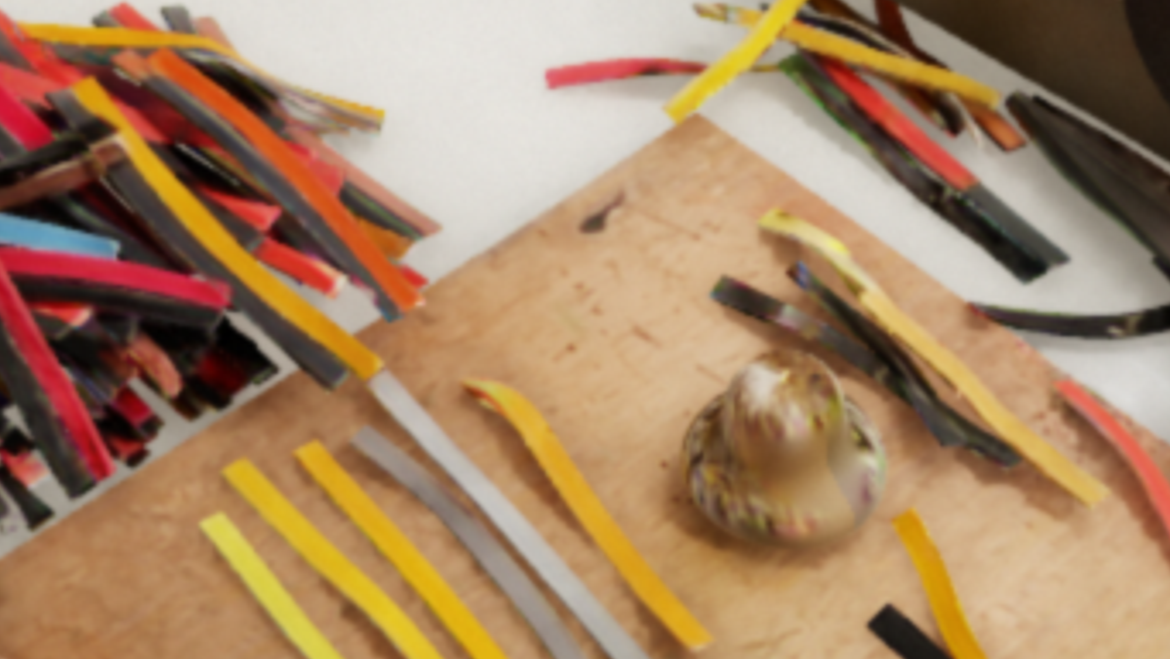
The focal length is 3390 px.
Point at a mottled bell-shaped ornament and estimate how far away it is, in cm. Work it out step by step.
Location: (814, 454)
Endpoints: (720, 394), (857, 531)
Size in the image = √((857 − 720)² + (531 − 394)²) = 194 px
Actual size ≈ 5.8 cm
Distance from the camera = focal length × actual size / size in the image = 3390 × 5.8 / 194 = 101.4 cm
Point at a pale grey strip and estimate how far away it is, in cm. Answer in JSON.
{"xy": [502, 509], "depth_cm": 102.9}
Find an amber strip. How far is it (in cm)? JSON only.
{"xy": [564, 468], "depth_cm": 103.5}
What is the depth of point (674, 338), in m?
1.084
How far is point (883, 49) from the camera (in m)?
1.181
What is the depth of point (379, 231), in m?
1.092
